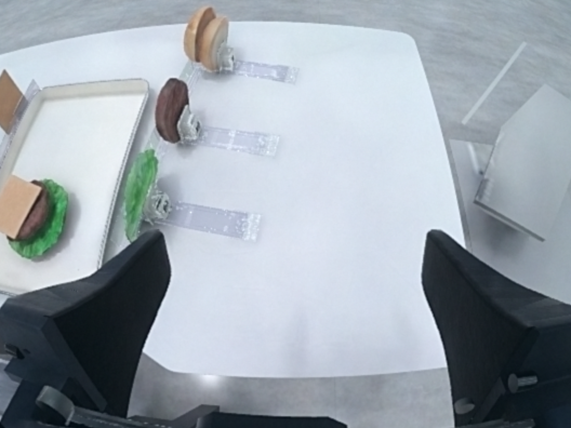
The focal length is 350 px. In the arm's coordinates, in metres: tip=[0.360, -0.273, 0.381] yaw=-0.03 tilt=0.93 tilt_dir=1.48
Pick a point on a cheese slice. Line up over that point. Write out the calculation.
Cheese slice: at (20, 206)
Going straight down, the gripper lands at: (284, 324)
Gap right in the picture ≈ -0.366 m
Gap up in the picture ≈ 0.113 m
Picture right, in the arm's axes = (cos(yaw), sin(yaw)) = (cos(-0.03), sin(-0.03)) = (1.000, -0.030)
Picture up, in the arm's axes = (-sin(yaw), cos(yaw)) = (0.030, 1.000)
Move = gap right · picture right + gap up · picture up = -0.366 · (1.000, -0.030) + 0.113 · (0.030, 1.000) = (-0.363, 0.124) m
Goal = tip + move = (0.360, -0.273) + (-0.363, 0.124) = (-0.003, -0.149) m
Distance to move = √((-0.363)² + 0.124²) = 0.384 m
Lined up before the move (within 0.02 m)? 0.384 ≥ 0.02, so no
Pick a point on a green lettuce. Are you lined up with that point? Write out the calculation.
Green lettuce: at (148, 172)
Going straight down, the gripper lands at: (284, 324)
Gap right in the picture ≈ -0.167 m
Gap up in the picture ≈ 0.158 m
Picture right, in the arm's axes = (cos(yaw), sin(yaw)) = (cos(-0.03), sin(-0.03)) = (1.000, -0.030)
Picture up, in the arm's axes = (-sin(yaw), cos(yaw)) = (0.030, 1.000)
Move = gap right · picture right + gap up · picture up = -0.167 · (1.000, -0.030) + 0.158 · (0.030, 1.000) = (-0.162, 0.163) m
Goal = tip + move = (0.360, -0.273) + (-0.162, 0.163) = (0.198, -0.110) m
Distance to move = √((-0.162)² + 0.163²) = 0.230 m
Lined up (within 0.02 m)? 0.230 ≥ 0.02, so no
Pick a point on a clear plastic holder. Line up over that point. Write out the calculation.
Clear plastic holder: at (236, 218)
Going straight down, the gripper lands at: (284, 324)
Gap right in the picture ≈ -0.063 m
Gap up in the picture ≈ 0.128 m
Picture right, in the arm's axes = (cos(yaw), sin(yaw)) = (cos(-0.03), sin(-0.03)) = (1.000, -0.030)
Picture up, in the arm's axes = (-sin(yaw), cos(yaw)) = (0.030, 1.000)
Move = gap right · picture right + gap up · picture up = -0.063 · (1.000, -0.030) + 0.128 · (0.030, 1.000) = (-0.059, 0.130) m
Goal = tip + move = (0.360, -0.273) + (-0.059, 0.130) = (0.301, -0.143) m
Distance to move = √((-0.059)² + 0.130²) = 0.143 m
Lined up before the move (within 0.02 m)? 0.143 ≥ 0.02, so no
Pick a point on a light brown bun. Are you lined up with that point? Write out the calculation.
Light brown bun: at (211, 38)
Going straight down, the gripper lands at: (284, 324)
Gap right in the picture ≈ -0.120 m
Gap up in the picture ≈ 0.376 m
Picture right, in the arm's axes = (cos(yaw), sin(yaw)) = (cos(-0.03), sin(-0.03)) = (1.000, -0.030)
Picture up, in the arm's axes = (-sin(yaw), cos(yaw)) = (0.030, 1.000)
Move = gap right · picture right + gap up · picture up = -0.120 · (1.000, -0.030) + 0.376 · (0.030, 1.000) = (-0.109, 0.380) m
Goal = tip + move = (0.360, -0.273) + (-0.109, 0.380) = (0.251, 0.107) m
Distance to move = √((-0.109)² + 0.380²) = 0.395 m
Lined up (within 0.02 m)? 0.395 ≥ 0.02, so no
